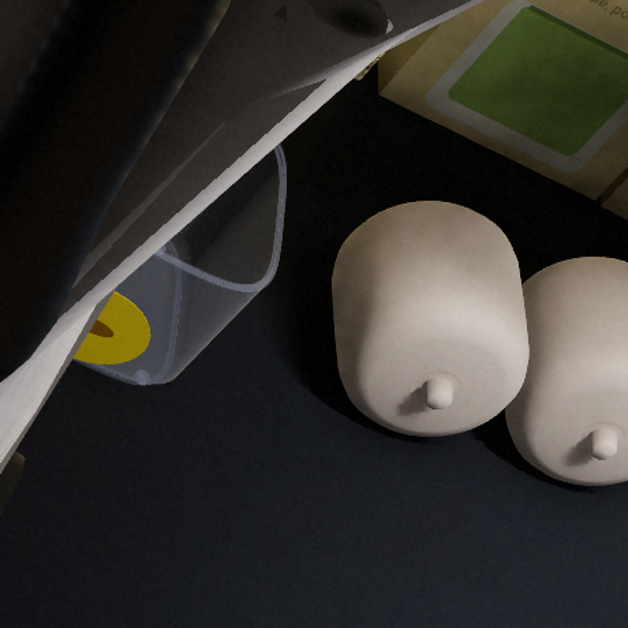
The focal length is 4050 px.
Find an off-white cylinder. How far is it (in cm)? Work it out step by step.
Position in the image: (460, 329)
Opposite edges: (417, 200), (441, 435)
Apparent size = √((441 − 417)² + (435 − 200)²) = 236 px
Physical size ≈ 4.1 cm
Depth = focal length × physical size / apparent size = 4050 × 4.1 / 236 = 70.4 cm
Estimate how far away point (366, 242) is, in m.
0.698
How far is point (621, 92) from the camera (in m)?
0.769
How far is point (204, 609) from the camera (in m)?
0.647
